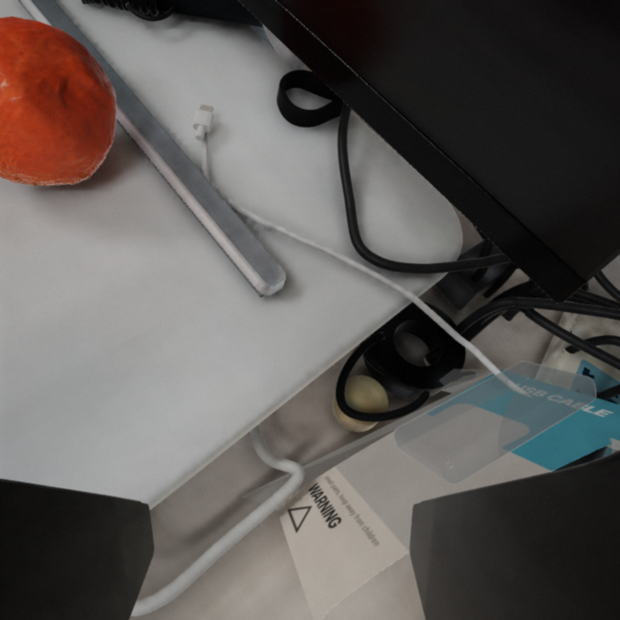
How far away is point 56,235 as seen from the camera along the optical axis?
26.0cm

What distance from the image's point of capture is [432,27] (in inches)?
6.94

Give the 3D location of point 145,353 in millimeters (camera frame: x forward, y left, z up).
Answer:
(239, 77, -21)

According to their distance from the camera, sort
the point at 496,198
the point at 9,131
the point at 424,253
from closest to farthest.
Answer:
1. the point at 496,198
2. the point at 9,131
3. the point at 424,253

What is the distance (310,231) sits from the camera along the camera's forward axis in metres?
0.29

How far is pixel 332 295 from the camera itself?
275 millimetres

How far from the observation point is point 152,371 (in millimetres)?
236

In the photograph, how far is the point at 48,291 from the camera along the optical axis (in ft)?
0.80

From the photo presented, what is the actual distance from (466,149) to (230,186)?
0.15 metres

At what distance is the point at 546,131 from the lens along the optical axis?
163 millimetres

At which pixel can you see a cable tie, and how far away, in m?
(306, 76), 0.343 m

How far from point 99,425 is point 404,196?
0.22m

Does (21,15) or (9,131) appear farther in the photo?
(21,15)

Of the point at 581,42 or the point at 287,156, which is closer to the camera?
the point at 581,42

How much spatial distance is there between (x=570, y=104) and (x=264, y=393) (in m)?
0.17

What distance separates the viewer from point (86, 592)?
7.1 cm

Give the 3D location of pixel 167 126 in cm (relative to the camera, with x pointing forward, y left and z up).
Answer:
(31.2, 8.7, 11.2)

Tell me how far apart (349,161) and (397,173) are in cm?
3.2
